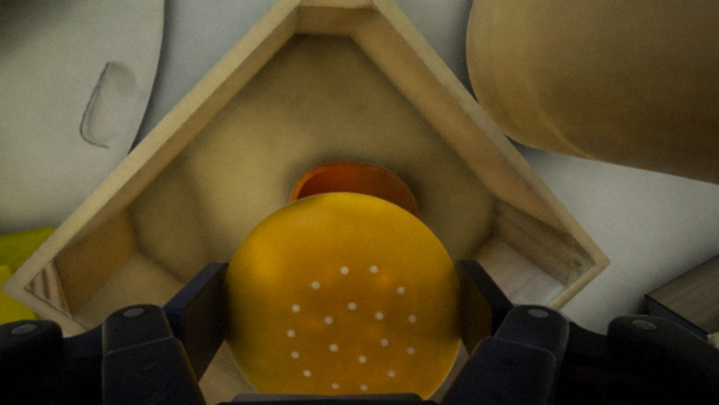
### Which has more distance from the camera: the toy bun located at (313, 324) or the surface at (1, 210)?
the surface at (1, 210)

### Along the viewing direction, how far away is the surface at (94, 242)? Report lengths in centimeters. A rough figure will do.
approx. 14 centimeters

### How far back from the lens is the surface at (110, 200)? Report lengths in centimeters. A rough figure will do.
approx. 12 centimeters

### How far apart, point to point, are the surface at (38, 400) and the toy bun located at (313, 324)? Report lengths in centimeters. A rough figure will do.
approx. 6 centimeters

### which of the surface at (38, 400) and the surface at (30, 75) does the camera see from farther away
the surface at (30, 75)

